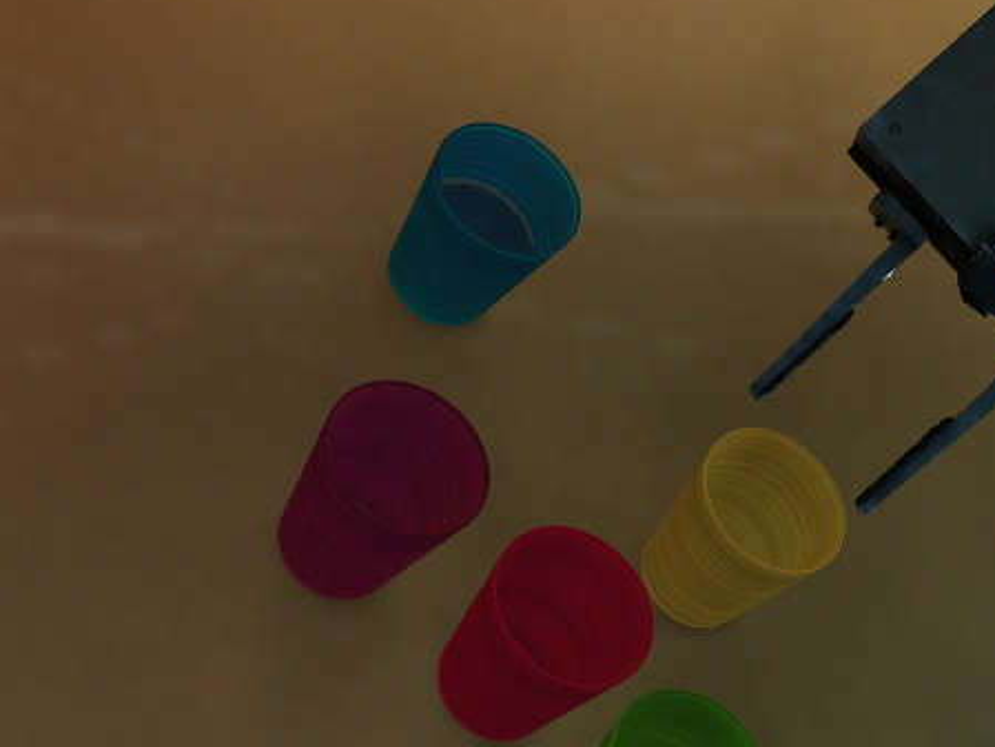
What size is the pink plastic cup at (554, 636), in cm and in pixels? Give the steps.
True span ≈ 9.9 cm
Endpoints: (492, 740), (610, 545)
Apparent span = √((610 - 492)² + (740 - 545)²) = 228 px
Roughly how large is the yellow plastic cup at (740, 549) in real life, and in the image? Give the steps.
True span ≈ 10.0 cm
Endpoints: (689, 625), (808, 450)
Apparent span = √((808 - 689)² + (625 - 450)²) = 212 px
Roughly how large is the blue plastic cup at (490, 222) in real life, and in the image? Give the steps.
True span ≈ 10.2 cm
Endpoints: (439, 325), (533, 137)
Apparent span = √((533 - 439)² + (325 - 137)²) = 210 px
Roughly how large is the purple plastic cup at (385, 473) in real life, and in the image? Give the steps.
True span ≈ 9.9 cm
Endpoints: (279, 550), (465, 417)
Apparent span = √((465 - 279)² + (550 - 417)²) = 229 px
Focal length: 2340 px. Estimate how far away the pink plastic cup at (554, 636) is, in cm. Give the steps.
Distance from the camera = focal length × true span / apparent span = 2340 × 9.9 / 228 = 101.6 cm
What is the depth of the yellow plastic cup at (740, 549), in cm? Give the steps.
Distance from the camera = focal length × true span / apparent span = 2340 × 10.0 / 212 = 110.4 cm
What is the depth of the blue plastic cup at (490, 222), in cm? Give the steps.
Distance from the camera = focal length × true span / apparent span = 2340 × 10.2 / 210 = 113.7 cm
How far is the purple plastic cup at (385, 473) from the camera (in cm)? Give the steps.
Distance from the camera = focal length × true span / apparent span = 2340 × 9.9 / 229 = 101.2 cm
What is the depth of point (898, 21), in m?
1.463
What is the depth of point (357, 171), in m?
1.167
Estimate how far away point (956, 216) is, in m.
0.944
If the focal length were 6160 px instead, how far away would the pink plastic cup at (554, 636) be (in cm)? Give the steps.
Distance from the camera = focal length × true span / apparent span = 6160 × 9.9 / 228 = 267.5 cm
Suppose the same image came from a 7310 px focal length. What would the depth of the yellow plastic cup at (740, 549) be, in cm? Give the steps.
Distance from the camera = focal length × true span / apparent span = 7310 × 10.0 / 212 = 344.8 cm
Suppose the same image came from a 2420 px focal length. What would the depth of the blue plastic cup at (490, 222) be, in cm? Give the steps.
Distance from the camera = focal length × true span / apparent span = 2420 × 10.2 / 210 = 117.5 cm
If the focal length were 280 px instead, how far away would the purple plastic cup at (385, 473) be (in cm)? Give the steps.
Distance from the camera = focal length × true span / apparent span = 280 × 9.9 / 229 = 12.1 cm
